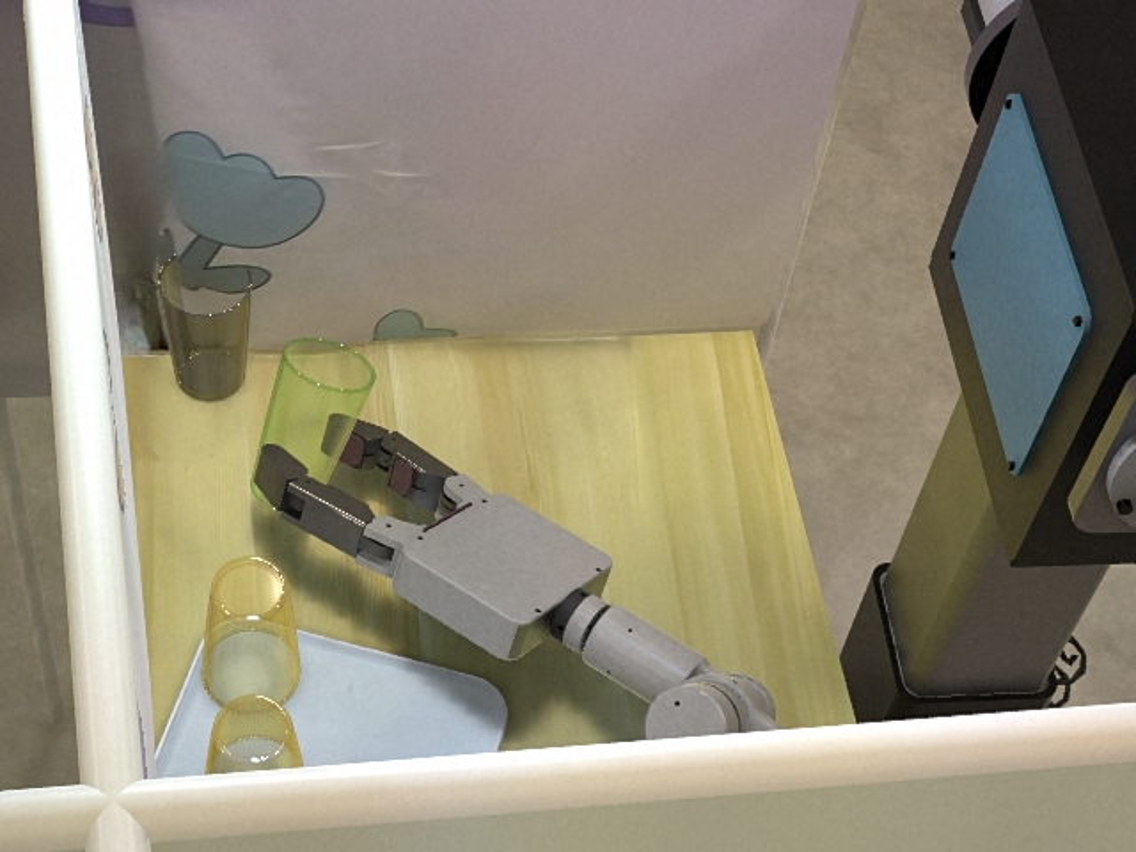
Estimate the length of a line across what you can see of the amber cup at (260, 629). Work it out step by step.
Physical span: about 7.2 cm
Endpoints: (205, 631), (296, 629)
Span in pixels = sqrt((296 - 205)^2 + (631 - 629)^2) = 91 px
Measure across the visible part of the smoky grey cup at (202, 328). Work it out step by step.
Physical span: about 7.5 cm
Endpoints: (165, 328), (250, 328)
Span in pixels = 250 - 165 = 85 px
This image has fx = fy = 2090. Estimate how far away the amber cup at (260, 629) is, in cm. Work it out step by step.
Depth = focal length * physical span / span in pixels = 2090 * 7.2 / 91 = 165.4 cm
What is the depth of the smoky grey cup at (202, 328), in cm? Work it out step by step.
Depth = focal length * physical span / span in pixels = 2090 * 7.5 / 85 = 184.4 cm
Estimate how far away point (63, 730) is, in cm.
253.9
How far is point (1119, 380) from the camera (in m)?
1.305
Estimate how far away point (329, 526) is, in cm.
172.1
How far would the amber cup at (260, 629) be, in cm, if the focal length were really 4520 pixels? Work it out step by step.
Depth = focal length * physical span / span in pixels = 4520 * 7.2 / 91 = 357.6 cm
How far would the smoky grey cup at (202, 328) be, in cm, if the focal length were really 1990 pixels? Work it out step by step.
Depth = focal length * physical span / span in pixels = 1990 * 7.5 / 85 = 175.6 cm
